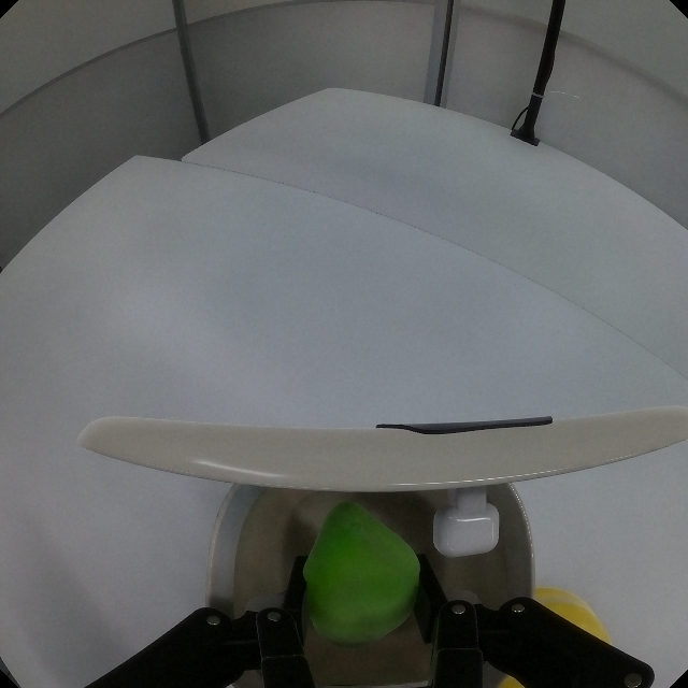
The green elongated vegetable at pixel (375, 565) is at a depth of 89 mm.
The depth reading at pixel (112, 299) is 351 mm.
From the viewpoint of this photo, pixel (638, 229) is 447 mm away.
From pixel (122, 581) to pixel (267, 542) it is 172 mm.
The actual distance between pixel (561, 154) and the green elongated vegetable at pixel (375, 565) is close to 927 mm.
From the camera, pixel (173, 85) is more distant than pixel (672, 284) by 528 mm.
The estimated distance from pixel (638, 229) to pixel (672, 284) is 149 mm.
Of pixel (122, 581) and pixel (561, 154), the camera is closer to pixel (122, 581).
